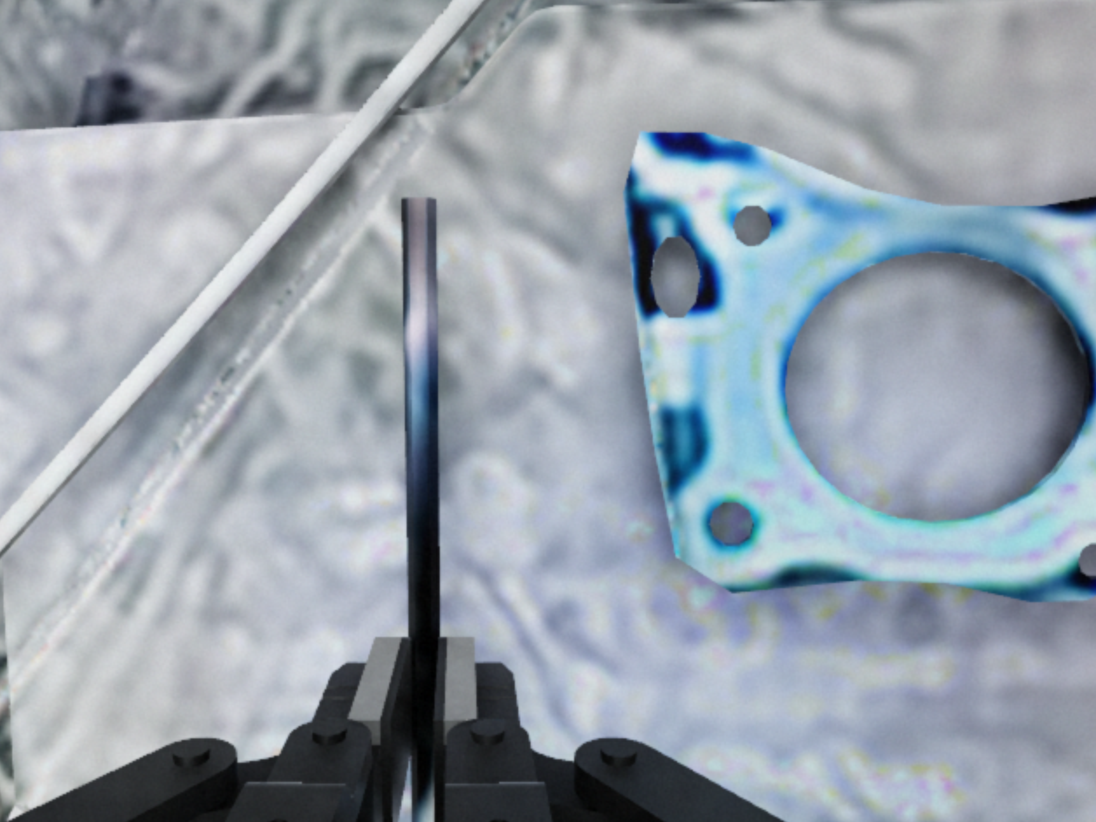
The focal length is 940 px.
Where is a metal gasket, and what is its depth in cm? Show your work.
Location: (1093, 494)
Edge pixels: (879, 581), (891, 193)
Apparent size = √((891 − 879)² + (581 − 193)²) = 388 px
Actual size ≈ 7.0 cm
Depth = focal length × actual size / apparent size = 940 × 7.0 / 388 = 17.0 cm
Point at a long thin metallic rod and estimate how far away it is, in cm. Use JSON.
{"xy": [416, 381], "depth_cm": 16.3}
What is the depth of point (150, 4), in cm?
22.6
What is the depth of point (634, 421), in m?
0.191
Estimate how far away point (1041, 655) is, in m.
0.183
